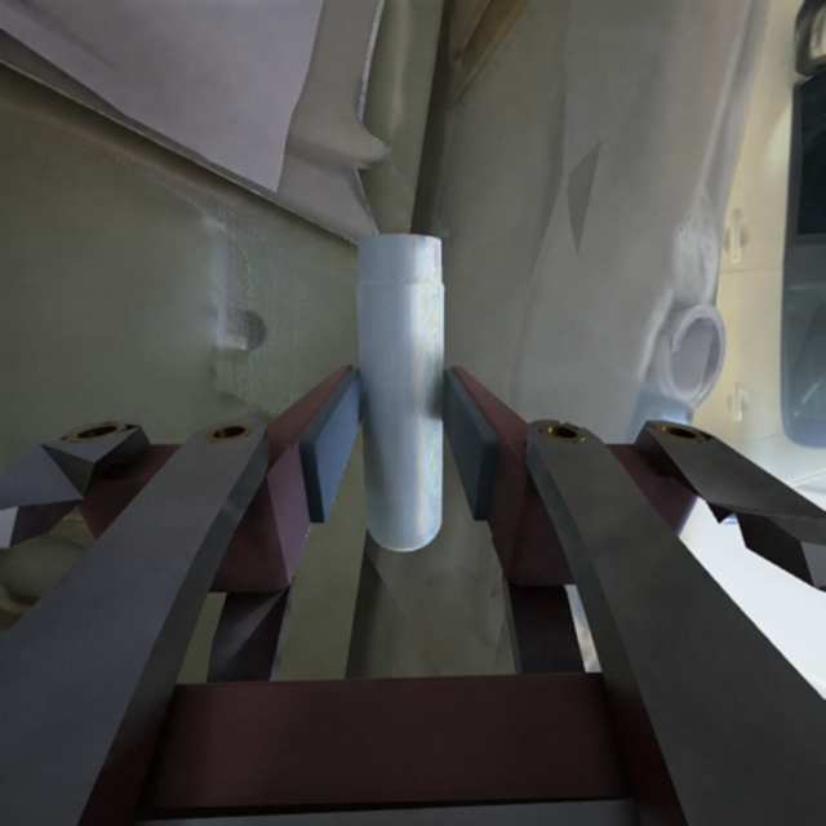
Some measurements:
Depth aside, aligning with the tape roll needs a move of 15 centimetres to the right and 3 centimetres up.
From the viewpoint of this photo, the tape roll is 14 centimetres away.
